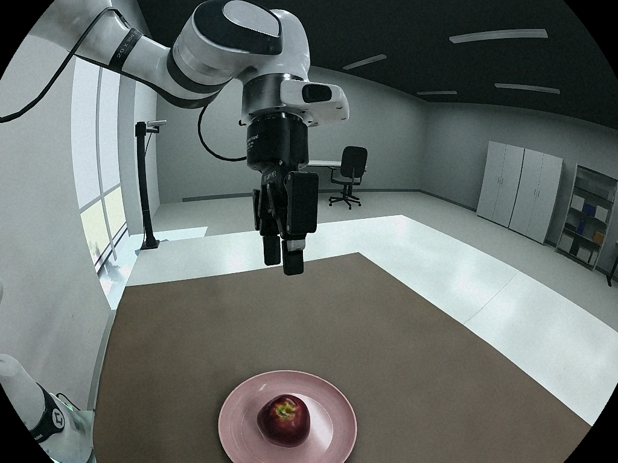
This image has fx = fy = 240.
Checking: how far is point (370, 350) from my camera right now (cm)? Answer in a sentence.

The camera sees point (370, 350) at a depth of 43 cm.

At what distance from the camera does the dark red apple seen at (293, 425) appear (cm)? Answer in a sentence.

In this image, the depth of the dark red apple seen at (293, 425) is roughly 21 cm.

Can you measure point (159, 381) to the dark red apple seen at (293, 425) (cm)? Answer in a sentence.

The Euclidean distance from point (159, 381) to the dark red apple seen at (293, 425) measures 27 cm.

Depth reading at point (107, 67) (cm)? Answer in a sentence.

Point (107, 67) sits 17 cm from the camera.

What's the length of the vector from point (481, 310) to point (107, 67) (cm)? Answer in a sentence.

The actual distance between point (481, 310) and point (107, 67) is close to 95 cm.

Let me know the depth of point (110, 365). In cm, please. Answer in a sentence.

From the lens, point (110, 365) is about 30 cm away.

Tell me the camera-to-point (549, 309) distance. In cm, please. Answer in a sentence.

From the lens, point (549, 309) is about 48 cm away.

